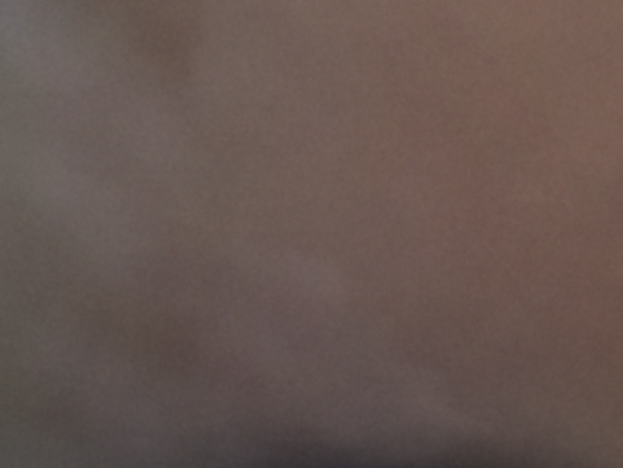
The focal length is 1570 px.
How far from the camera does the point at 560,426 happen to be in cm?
9.1

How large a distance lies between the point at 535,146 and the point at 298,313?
16 mm

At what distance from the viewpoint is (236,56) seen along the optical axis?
0.076 metres

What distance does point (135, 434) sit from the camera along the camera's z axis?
92mm

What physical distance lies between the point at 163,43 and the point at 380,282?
0.71 inches

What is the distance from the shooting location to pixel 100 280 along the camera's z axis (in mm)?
85

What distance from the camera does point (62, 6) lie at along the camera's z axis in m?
0.075

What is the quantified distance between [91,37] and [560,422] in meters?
0.035

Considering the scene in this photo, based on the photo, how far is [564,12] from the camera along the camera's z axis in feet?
0.243

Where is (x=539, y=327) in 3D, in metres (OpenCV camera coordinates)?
(0.013, 0.005, 0.086)

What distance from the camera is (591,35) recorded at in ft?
0.245

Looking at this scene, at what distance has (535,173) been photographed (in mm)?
80

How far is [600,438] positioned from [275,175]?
26mm

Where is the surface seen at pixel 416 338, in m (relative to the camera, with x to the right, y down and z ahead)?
(0.006, 0.006, 0.087)

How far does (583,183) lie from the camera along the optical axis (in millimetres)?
80

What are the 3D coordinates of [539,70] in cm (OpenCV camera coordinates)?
(1.1, -0.8, 7.6)
